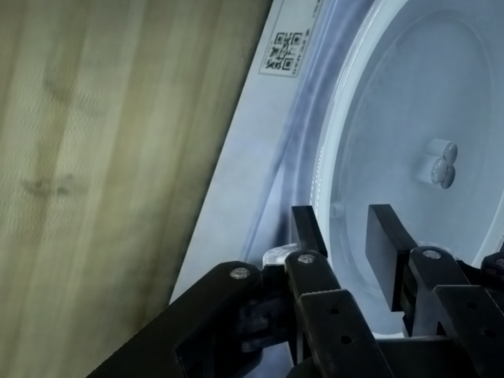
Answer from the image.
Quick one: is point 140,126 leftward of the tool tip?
yes

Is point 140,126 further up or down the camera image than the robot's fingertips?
up

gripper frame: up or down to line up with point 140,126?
up

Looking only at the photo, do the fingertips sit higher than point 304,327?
yes

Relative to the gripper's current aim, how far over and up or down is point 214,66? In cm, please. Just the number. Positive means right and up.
[-4.7, +5.4]

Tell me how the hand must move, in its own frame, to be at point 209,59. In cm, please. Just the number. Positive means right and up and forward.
[-4.9, +5.7, +5.2]

